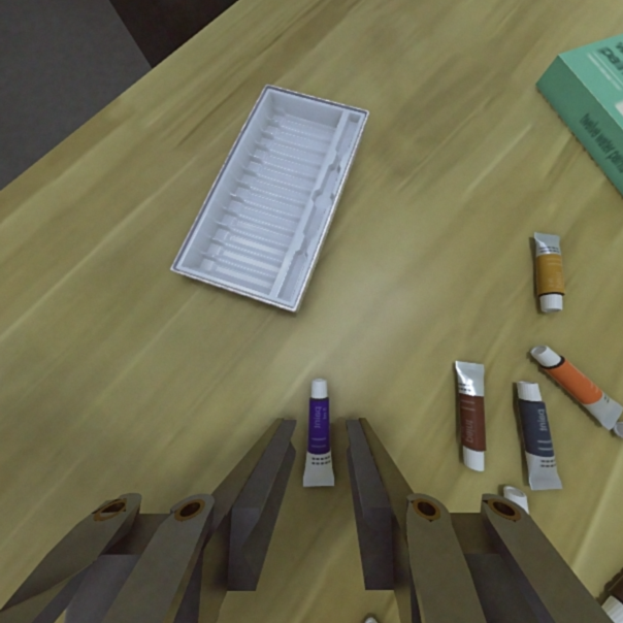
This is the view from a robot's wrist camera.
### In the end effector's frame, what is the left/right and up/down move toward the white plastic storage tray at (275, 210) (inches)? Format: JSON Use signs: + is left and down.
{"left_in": 1.5, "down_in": -6.3}

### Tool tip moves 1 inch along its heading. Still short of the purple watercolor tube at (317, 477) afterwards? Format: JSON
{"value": false}

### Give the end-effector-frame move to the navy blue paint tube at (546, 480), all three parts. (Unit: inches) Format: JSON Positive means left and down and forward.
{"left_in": -5.6, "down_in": 1.3, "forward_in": 0.6}

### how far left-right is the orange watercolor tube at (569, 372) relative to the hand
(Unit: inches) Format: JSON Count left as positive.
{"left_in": -6.4}

